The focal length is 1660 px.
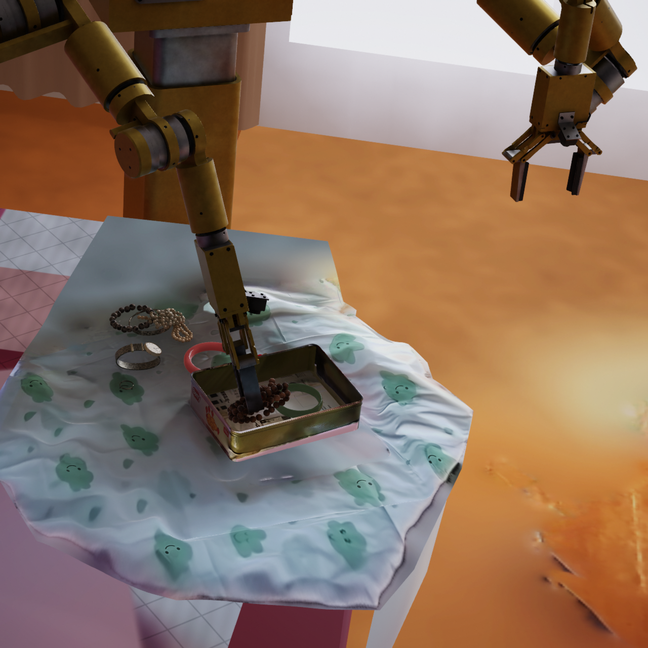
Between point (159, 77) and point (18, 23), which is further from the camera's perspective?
point (159, 77)

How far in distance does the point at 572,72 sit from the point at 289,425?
0.739 metres

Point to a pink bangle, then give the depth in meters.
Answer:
(200, 348), 2.404 meters

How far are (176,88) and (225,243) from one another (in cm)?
60.2

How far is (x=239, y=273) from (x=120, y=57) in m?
0.320

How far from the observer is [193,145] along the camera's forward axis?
2140 mm

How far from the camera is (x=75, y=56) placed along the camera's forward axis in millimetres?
2170

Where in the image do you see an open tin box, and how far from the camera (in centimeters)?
(214, 378), 232.1 centimeters

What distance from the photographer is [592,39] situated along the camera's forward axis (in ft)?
8.583

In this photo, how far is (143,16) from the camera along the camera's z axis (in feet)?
8.569

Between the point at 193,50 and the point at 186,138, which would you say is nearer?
the point at 186,138

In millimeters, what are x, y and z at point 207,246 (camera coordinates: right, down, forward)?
(-153, -102, 2188)

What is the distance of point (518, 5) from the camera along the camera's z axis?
8.913 ft

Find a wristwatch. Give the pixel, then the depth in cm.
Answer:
(154, 350), 235.1 cm

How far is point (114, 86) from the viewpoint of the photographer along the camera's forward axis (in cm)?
213.7

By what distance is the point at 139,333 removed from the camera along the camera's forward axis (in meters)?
2.431

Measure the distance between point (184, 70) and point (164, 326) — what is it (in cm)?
50.6

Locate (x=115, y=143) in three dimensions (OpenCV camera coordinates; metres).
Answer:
(-0.268, -0.232, 2.127)

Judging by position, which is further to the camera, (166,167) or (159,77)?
(159,77)

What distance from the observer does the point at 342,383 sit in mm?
2329
